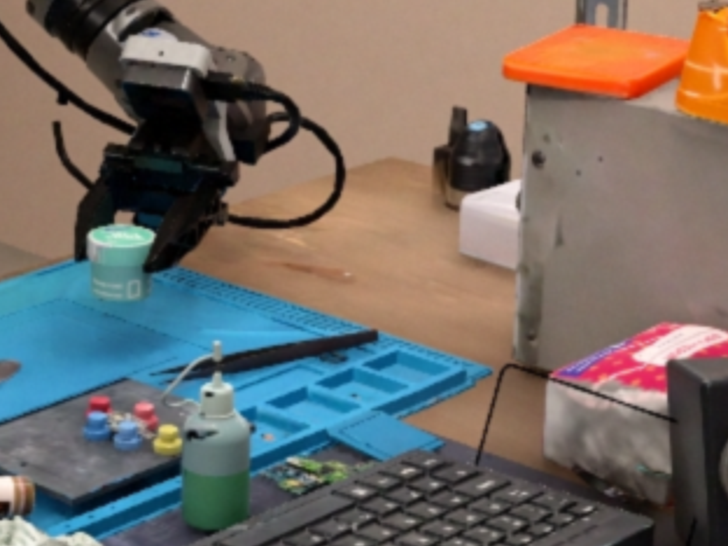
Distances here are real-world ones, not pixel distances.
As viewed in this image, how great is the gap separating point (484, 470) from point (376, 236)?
413mm

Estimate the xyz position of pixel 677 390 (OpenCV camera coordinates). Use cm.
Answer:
(14.7, 5.5, 124.6)

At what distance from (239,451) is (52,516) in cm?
9.9

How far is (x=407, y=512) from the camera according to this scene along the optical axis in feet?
4.105

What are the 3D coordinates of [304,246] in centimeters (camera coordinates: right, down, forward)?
(-3.7, -1.7, 167.4)

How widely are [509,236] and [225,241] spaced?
183 mm

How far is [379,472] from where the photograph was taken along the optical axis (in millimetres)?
1304

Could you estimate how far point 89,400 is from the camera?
4.524 feet

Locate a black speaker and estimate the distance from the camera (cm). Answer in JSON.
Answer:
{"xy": [726, 449], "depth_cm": 121.1}

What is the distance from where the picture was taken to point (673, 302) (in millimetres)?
1394

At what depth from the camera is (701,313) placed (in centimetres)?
138.4

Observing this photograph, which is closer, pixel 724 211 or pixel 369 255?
pixel 724 211

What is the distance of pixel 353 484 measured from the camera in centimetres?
128.4

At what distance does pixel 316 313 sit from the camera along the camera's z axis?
1.550 m

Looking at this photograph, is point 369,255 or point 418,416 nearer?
point 418,416

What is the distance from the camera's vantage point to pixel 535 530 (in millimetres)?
1228

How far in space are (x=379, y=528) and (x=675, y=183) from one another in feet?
0.876
